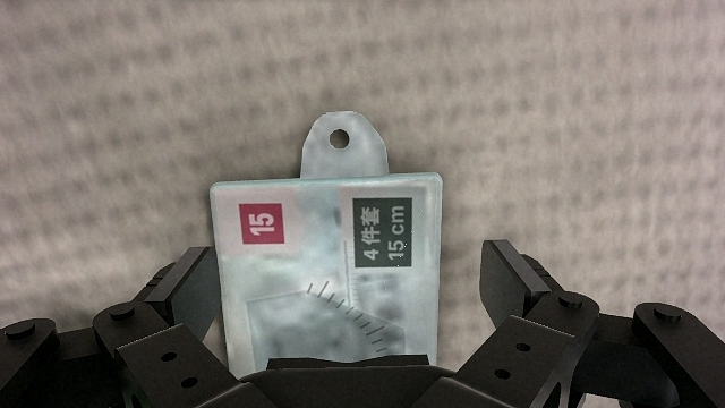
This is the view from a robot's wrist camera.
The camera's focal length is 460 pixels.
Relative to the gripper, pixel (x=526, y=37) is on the right.
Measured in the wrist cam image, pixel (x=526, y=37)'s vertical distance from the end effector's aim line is 0.072 meters up.
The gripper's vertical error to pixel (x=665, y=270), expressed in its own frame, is 0.009 meters down.
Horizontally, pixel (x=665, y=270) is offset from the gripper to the right.
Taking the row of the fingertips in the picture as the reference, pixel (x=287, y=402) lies below it.
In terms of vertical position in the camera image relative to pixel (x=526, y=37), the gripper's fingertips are further down.
